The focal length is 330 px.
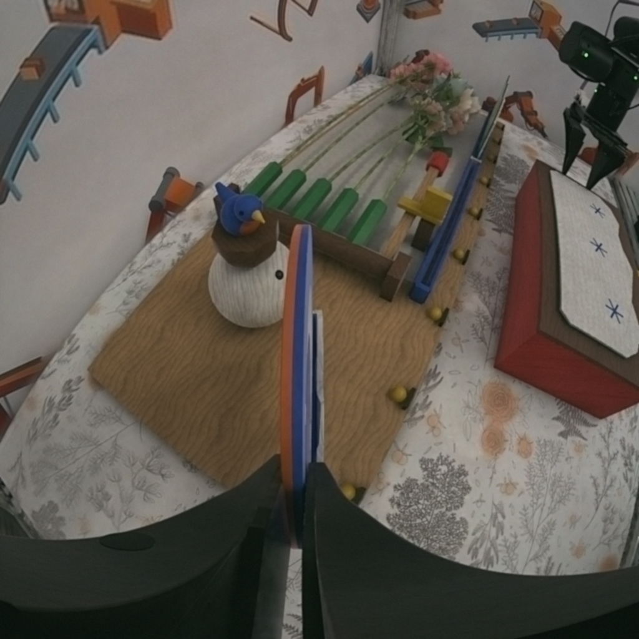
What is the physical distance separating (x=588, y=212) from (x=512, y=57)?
570mm

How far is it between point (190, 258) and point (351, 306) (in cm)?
18.7

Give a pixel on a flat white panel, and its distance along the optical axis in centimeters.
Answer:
(611,317), 23.7 centimeters

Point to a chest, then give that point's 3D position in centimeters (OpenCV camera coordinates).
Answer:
[542, 360], at (21.1, 3.9, 26.0)

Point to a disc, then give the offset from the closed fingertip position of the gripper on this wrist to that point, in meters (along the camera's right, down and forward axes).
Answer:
(299, 447), offset (0.002, -0.014, -0.027)

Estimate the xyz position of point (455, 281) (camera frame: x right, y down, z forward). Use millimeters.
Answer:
(152, -43, 345)

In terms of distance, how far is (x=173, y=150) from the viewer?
35.4 cm

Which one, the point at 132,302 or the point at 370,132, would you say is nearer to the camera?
the point at 132,302

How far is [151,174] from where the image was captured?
343mm

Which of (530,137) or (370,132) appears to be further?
(530,137)

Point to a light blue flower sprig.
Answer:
(460, 85)

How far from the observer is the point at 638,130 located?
449 mm

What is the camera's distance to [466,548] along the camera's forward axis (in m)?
0.220

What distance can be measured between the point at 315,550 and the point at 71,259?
1.272 feet

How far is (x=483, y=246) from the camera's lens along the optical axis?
1.291 ft

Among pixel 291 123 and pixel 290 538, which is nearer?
pixel 290 538

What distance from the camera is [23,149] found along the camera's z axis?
0.179 metres

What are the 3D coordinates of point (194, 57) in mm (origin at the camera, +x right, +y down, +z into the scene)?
(-153, -321, 291)

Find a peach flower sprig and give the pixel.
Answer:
(435,145)

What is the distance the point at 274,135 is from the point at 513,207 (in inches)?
17.06

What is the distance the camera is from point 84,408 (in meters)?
0.268

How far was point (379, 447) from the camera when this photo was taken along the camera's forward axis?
0.257 metres
